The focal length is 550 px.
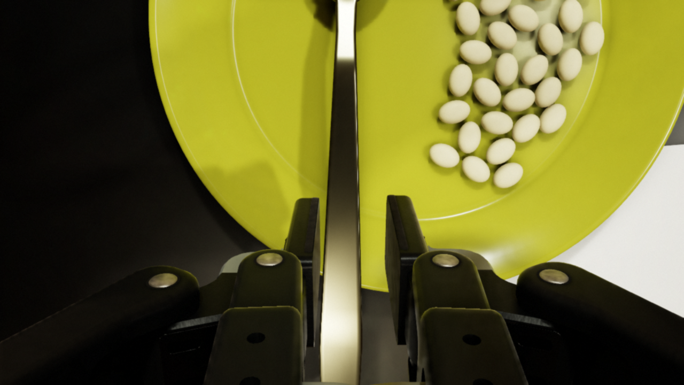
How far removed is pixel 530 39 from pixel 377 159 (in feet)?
0.239

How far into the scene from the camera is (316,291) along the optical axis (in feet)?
0.422

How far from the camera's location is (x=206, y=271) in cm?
22.0

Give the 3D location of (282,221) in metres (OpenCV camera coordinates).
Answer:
(-0.022, 0.011, 0.202)

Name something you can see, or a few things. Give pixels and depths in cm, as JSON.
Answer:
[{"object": "white bean", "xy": [489, 92], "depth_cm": 20.2}, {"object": "metal utensil", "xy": [346, 356], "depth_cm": 20.3}]

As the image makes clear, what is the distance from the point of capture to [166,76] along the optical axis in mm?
191

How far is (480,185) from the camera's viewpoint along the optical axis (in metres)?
0.213

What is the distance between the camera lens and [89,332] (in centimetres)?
8.2

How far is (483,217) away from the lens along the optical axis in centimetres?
21.1

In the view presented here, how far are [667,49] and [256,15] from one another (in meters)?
0.148

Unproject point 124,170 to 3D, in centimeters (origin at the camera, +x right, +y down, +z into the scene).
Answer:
(-8.5, -0.8, 21.4)

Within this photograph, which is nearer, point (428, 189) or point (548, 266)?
point (548, 266)

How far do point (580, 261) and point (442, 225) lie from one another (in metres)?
0.058

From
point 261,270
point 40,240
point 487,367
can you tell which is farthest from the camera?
point 40,240

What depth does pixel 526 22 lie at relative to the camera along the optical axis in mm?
198

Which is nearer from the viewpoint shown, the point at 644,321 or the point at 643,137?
the point at 644,321

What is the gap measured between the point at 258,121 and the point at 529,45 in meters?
0.106

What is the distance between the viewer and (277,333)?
0.242ft
